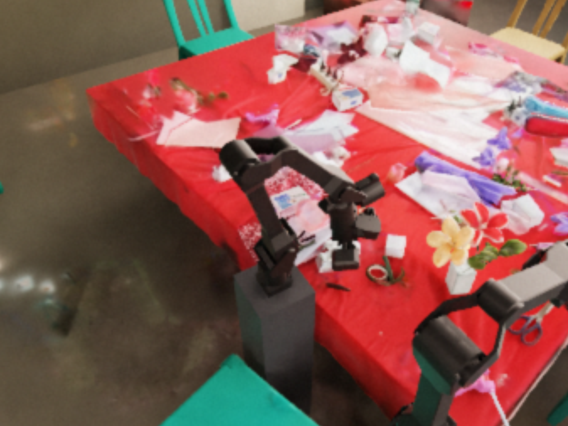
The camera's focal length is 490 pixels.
Find the depth of the pink paper at pixel (191, 133). I need it in meters. Number only.
1.77

what depth is the point at (169, 138) at
I need it in meters. Number only.
1.75

Tell me how far into the scene the purple paper at pixel (498, 191) sits, measured from the camera. I need it in meters. Number only.
1.45

I wonder if the point at (258, 202) is further away from the camera than the point at (203, 36). (Y/N)
N

What's the 3D distance the purple paper at pixel (498, 191) to the pink paper at pixel (191, 133) (meters)? Number only.
1.05

In the actual world, the point at (258, 202) is how far from the point at (203, 36) (meters)? Number only.
1.99

how far is it the point at (457, 229) to the point at (169, 138)
I need it in meters. Number only.
1.07

Pick the farther one: the point at (332, 145) or the point at (309, 383).
point at (332, 145)

